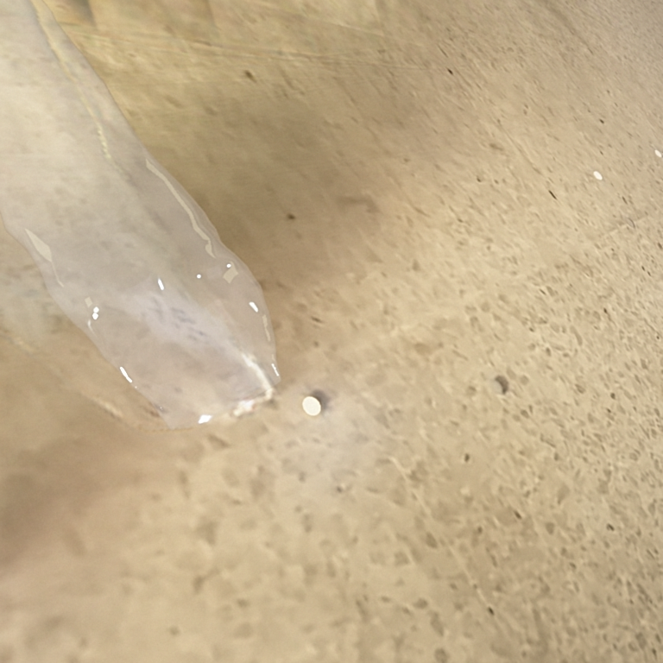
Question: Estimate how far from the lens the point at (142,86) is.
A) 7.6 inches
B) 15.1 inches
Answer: B

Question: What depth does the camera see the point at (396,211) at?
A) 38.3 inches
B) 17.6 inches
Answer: B

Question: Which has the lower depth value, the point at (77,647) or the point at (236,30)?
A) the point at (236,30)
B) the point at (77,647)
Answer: B

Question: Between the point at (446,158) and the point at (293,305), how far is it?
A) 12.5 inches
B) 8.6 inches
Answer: B

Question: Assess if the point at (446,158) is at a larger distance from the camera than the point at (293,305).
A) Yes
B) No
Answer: A

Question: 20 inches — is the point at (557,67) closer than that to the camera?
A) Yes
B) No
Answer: B

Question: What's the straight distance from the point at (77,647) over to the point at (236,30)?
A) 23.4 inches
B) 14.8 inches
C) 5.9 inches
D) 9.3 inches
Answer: B

